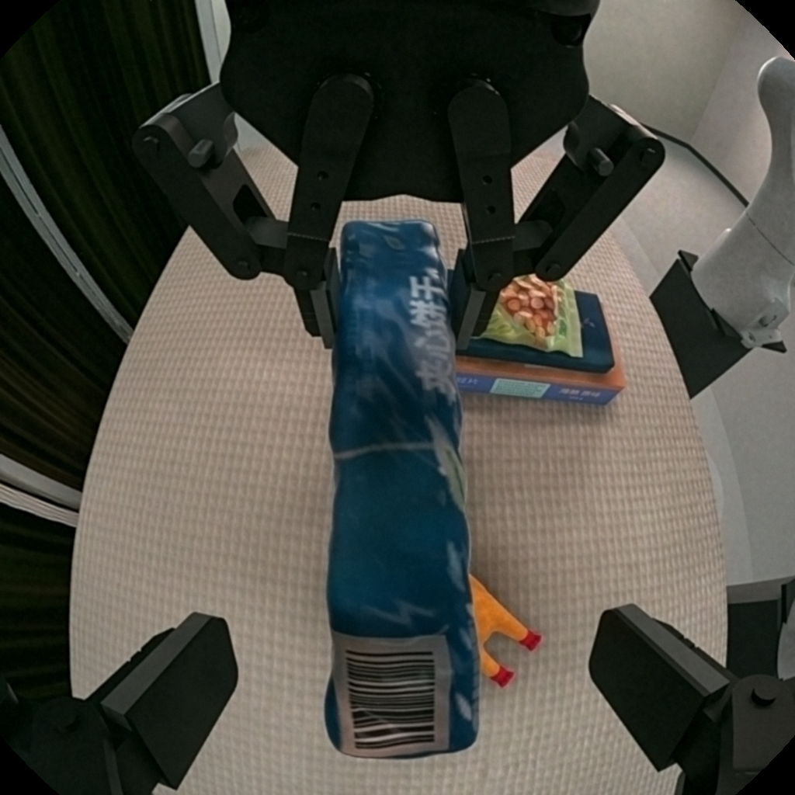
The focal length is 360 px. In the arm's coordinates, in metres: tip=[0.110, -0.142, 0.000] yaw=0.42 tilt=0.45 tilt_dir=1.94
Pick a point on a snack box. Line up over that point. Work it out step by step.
Snack box: pixel (500, 380)
Spot straight below the gripper: (413, 637)
Error right in the picture ≈ 0.080 m
Error up in the picture ≈ 0.156 m
Picture right, in the arm's axes = (cos(yaw), sin(yaw)) = (cos(0.42), sin(0.42)) = (0.913, 0.408)
Picture up, in the arm's axes = (-sin(yaw), cos(yaw)) = (-0.408, 0.913)
Move = error right × picture right + error up × picture up = 0.080 × (0.913, 0.408) + 0.156 × (-0.408, 0.913) = (0.009, 0.175) m
Target = tip + move = (0.110, -0.142) + (0.009, 0.175) = (0.119, 0.033) m
Length of the move = √(0.009² + 0.175²) = 0.175 m
Lined up before moving (within 0.02 m)? 0.175 ≥ 0.02, so no
